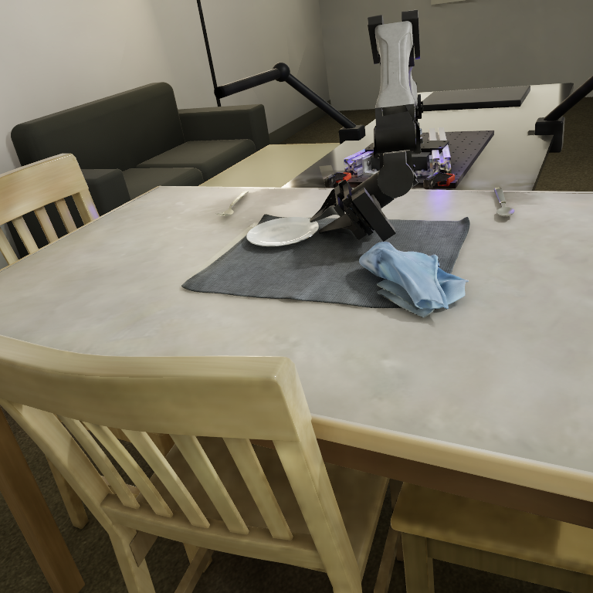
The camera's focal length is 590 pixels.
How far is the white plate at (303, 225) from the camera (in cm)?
115.5
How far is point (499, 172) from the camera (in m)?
1.369
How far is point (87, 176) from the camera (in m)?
2.485
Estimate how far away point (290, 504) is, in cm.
94.3
